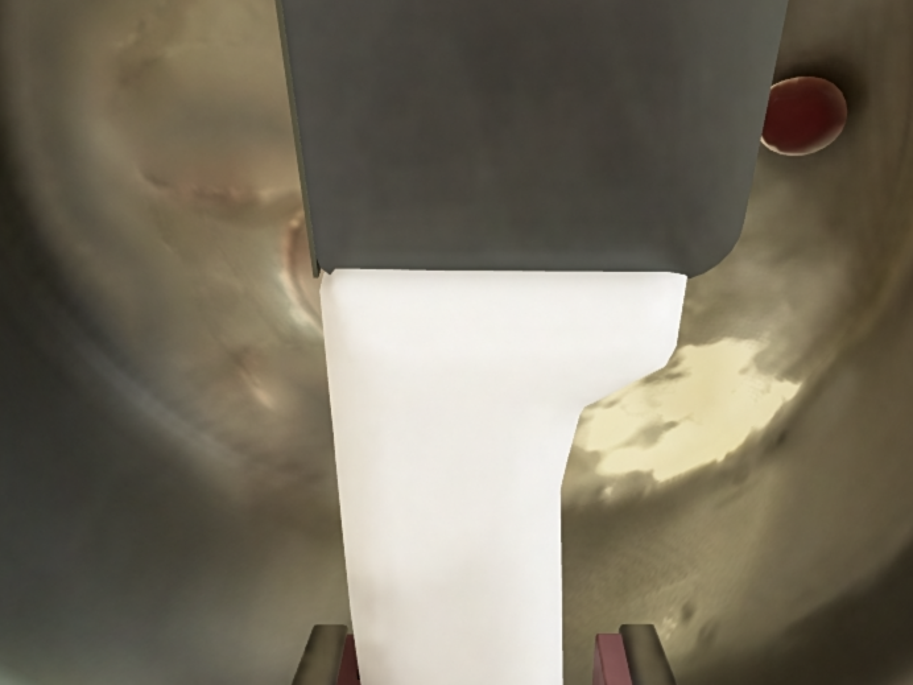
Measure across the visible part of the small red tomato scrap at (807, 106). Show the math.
Physical size ≈ 1.8 cm
Edges: (798, 155), (814, 76)
Size in the image = √((814 − 798)² + (155 − 76)²) = 81 px
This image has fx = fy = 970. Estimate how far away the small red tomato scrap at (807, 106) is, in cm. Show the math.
Distance = focal length × physical size / size in the image = 970 × 1.8 / 81 = 21.6 cm
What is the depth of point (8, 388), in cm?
25.5
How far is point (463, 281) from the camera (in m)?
0.074
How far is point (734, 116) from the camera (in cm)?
6.6
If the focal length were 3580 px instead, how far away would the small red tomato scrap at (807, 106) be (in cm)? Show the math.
Distance = focal length × physical size / size in the image = 3580 × 1.8 / 81 = 79.6 cm
